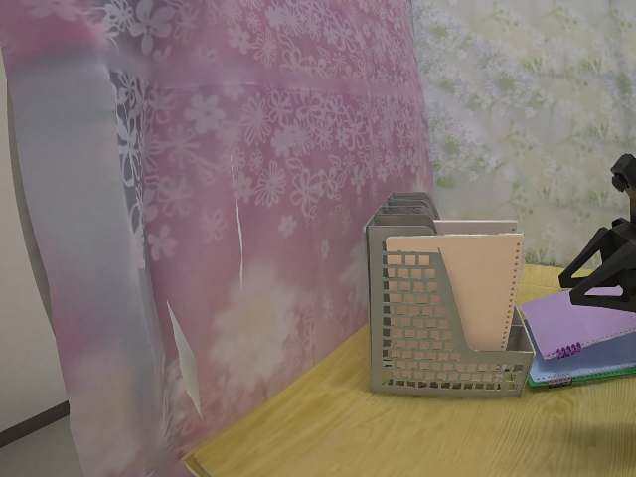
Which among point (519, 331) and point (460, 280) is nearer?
point (460, 280)

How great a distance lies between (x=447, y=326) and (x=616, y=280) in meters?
0.25

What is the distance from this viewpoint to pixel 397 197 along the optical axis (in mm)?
717

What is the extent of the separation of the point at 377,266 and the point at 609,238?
294 millimetres

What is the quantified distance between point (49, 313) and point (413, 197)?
0.69 meters

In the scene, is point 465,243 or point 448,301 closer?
point 465,243

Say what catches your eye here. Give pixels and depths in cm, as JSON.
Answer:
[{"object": "grey file organizer", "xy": [399, 223], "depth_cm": 49.0}, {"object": "peach spiral binder", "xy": [493, 282], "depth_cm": 39.4}]

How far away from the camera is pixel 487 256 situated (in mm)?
384

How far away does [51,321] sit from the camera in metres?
0.28

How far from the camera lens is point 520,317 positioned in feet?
1.59

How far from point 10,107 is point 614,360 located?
3.051ft

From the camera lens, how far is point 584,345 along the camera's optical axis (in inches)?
15.30

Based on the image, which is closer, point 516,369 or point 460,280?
point 460,280

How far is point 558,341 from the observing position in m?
0.43

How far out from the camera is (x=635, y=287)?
0.669 feet

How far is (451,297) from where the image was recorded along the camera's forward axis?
1.355 feet

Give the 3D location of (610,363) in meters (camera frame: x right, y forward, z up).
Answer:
(0.505, 0.382, -0.215)

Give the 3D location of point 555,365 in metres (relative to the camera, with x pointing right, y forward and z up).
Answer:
(0.400, 0.429, -0.214)
